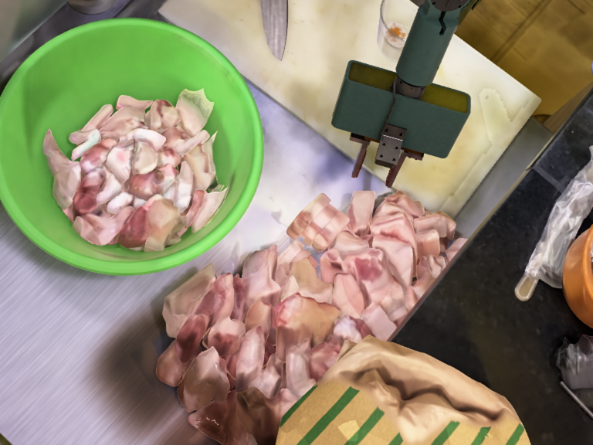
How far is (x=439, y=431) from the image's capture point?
0.776 m

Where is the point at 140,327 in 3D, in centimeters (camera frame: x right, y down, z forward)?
(-20.6, 13.8, 104.3)

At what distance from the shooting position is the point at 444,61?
118.4cm

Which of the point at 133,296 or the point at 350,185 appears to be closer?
the point at 133,296

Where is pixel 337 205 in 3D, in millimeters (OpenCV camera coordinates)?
(57, -23, 1119)

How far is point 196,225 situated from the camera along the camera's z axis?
1.023 m

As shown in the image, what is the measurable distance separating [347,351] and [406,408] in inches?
3.63

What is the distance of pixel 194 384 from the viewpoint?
97.6 centimetres

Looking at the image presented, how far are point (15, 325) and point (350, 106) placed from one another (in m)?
0.514

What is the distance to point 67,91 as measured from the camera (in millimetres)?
1039

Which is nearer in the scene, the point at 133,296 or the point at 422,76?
the point at 422,76

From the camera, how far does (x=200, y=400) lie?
0.975 m

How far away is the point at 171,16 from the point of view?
1145 millimetres

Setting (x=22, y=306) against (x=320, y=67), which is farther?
(x=320, y=67)

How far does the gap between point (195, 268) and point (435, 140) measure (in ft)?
1.188

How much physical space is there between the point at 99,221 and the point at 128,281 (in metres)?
0.092

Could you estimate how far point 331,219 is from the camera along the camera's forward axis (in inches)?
41.28
